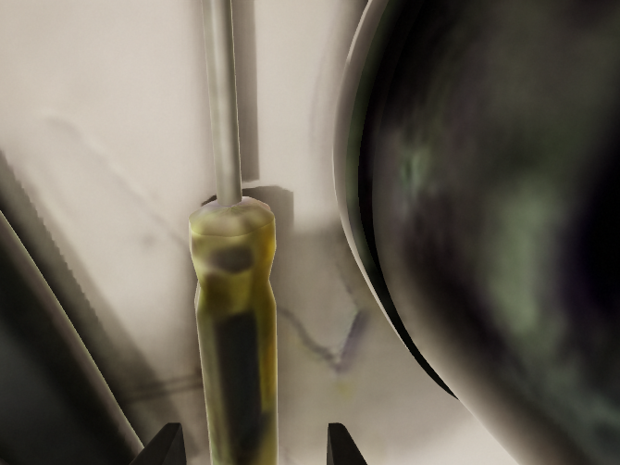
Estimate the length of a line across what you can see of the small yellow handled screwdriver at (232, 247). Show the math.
True size ≈ 1.9 cm
Opposite edges: (189, 248), (275, 247)
Size in the image = √((275 − 189)² + (248 − 247)²) = 86 px
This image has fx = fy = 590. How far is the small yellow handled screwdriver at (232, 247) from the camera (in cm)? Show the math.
Depth = focal length × true size ÷ size in the image = 590 × 1.9 ÷ 86 = 13.0 cm
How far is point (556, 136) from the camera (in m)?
0.080
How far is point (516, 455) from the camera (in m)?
0.111
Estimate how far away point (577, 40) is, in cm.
7.9
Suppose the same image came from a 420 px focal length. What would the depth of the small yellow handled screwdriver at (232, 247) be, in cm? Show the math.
Depth = focal length × true size ÷ size in the image = 420 × 1.9 ÷ 86 = 9.3 cm
